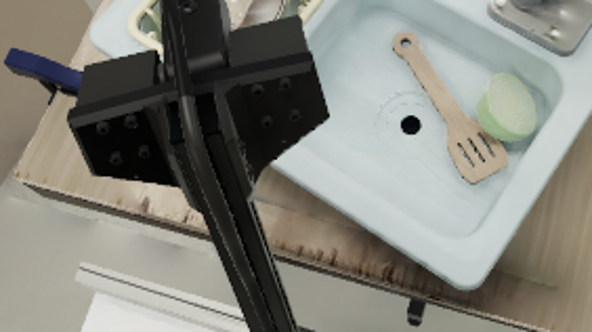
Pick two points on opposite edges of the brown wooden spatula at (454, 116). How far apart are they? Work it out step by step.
True size: about 15.8 cm
Edge pixels: (403, 29), (490, 176)
Size in pixels = sqrt((490 - 403)^2 + (176 - 29)^2) = 171 px
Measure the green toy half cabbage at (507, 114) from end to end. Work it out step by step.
True size: about 5.5 cm
Edge pixels: (490, 80), (520, 139)
Size in pixels = sqrt((520 - 490)^2 + (139 - 80)^2) = 66 px
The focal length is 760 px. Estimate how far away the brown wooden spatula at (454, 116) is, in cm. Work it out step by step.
Distance = focal length * true size / size in pixels = 760 * 15.8 / 171 = 70.2 cm
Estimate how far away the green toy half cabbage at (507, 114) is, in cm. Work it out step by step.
Distance = focal length * true size / size in pixels = 760 * 5.5 / 66 = 63.3 cm
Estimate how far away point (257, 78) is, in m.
0.31
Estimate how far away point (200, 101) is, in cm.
31.4
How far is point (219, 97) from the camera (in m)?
0.30
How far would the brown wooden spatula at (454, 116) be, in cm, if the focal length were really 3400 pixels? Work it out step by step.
Distance = focal length * true size / size in pixels = 3400 * 15.8 / 171 = 314.2 cm
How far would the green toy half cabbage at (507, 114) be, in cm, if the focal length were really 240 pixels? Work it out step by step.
Distance = focal length * true size / size in pixels = 240 * 5.5 / 66 = 20.0 cm
